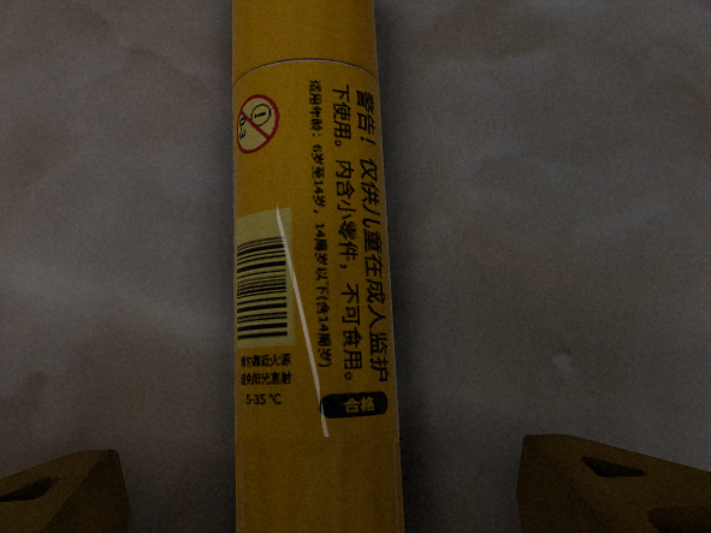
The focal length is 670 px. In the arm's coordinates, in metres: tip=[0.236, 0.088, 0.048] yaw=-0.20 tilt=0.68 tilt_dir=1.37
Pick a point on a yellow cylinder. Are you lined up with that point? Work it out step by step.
Yellow cylinder: pixel (308, 10)
Spot straight below the gripper: (330, 448)
Error right in the picture ≈ -0.001 m
Error up in the picture ≈ 0.068 m
Picture right, in the arm's axes = (cos(yaw), sin(yaw)) = (cos(-0.20), sin(-0.20)) = (0.980, -0.199)
Picture up, in the arm's axes = (-sin(yaw), cos(yaw)) = (0.199, 0.980)
Move = error right × picture right + error up × picture up = -0.001 × (0.980, -0.199) + 0.068 × (0.199, 0.980) = (0.013, 0.067) m
Goal = tip + move = (0.236, 0.088) + (0.013, 0.067) = (0.249, 0.155) m
Length of the move = √(0.013² + 0.067²) = 0.068 m
Lined up (within 0.02 m)? 0.068 ≥ 0.02, so no
